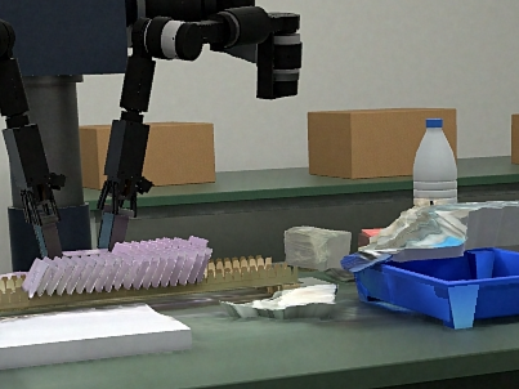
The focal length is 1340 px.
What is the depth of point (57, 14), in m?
2.470
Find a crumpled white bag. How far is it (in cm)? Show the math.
Position in the image: (287, 303)
Endpoints: (222, 305), (333, 300)
Size in the image = sqrt((333 - 222)^2 + (305 - 300)^2) = 111 px
Physical size: about 15.6 cm
Depth = focal length * physical size / size in the image = 1340 * 15.6 / 111 = 188.3 cm
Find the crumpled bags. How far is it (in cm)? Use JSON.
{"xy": [479, 220], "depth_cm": 207.7}
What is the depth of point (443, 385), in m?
1.670
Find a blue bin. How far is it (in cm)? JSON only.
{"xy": [506, 282], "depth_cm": 179.1}
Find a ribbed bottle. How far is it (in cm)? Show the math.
Position in the image: (433, 160)
Endpoints: (414, 162), (455, 162)
Size in the image = 455 - 414 = 41 px
Physical size: about 7.4 cm
Depth = focal length * physical size / size in the image = 1340 * 7.4 / 41 = 241.9 cm
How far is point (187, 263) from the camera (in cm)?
200.4
